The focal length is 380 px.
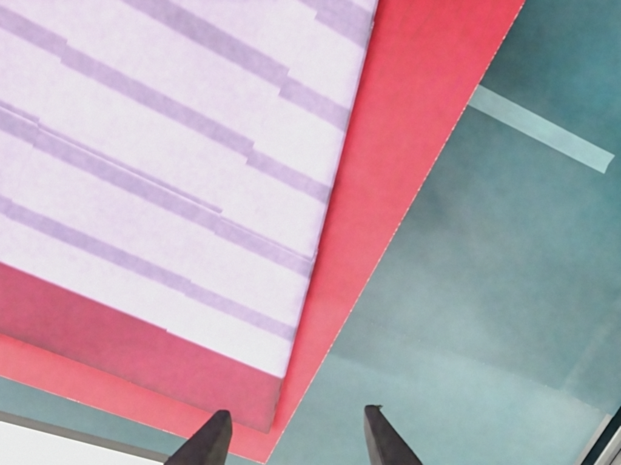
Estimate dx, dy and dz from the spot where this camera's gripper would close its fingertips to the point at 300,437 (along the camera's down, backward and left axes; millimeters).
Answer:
(91, -155, 3)

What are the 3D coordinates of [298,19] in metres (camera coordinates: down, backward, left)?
(-0.068, -0.121, 0.004)

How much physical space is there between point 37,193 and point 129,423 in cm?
18.7

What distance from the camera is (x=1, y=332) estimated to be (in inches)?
5.41

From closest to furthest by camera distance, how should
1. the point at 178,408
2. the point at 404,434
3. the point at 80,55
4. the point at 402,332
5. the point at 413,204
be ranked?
the point at 80,55 → the point at 178,408 → the point at 413,204 → the point at 402,332 → the point at 404,434

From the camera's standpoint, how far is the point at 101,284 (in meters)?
0.136

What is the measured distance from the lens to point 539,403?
275 millimetres

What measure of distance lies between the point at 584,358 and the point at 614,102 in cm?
17.1

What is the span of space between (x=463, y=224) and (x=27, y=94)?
0.723ft

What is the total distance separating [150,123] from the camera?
125 mm

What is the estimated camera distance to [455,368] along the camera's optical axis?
261 millimetres

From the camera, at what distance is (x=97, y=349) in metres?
0.142

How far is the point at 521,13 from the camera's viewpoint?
208mm

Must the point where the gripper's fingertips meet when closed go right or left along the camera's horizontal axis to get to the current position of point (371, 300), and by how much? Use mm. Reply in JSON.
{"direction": "right", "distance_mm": 43}

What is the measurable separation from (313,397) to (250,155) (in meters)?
0.188

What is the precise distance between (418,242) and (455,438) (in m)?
0.153

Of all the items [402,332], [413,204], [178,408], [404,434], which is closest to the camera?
[178,408]

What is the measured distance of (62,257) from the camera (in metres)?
0.133

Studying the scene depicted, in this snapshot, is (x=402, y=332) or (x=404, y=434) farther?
(x=404, y=434)

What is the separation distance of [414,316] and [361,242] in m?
0.124

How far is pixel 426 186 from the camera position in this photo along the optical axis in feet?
0.747

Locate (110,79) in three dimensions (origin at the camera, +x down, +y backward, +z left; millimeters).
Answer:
(-49, -121, 63)

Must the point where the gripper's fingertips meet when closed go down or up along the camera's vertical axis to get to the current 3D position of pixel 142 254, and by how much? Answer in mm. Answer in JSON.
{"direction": "up", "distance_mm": 44}

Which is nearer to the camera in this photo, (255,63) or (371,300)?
(255,63)

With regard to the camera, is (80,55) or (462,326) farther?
(462,326)

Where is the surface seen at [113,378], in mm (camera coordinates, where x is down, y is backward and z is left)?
(58, -151, 78)

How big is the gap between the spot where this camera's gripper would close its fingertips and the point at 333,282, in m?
0.053
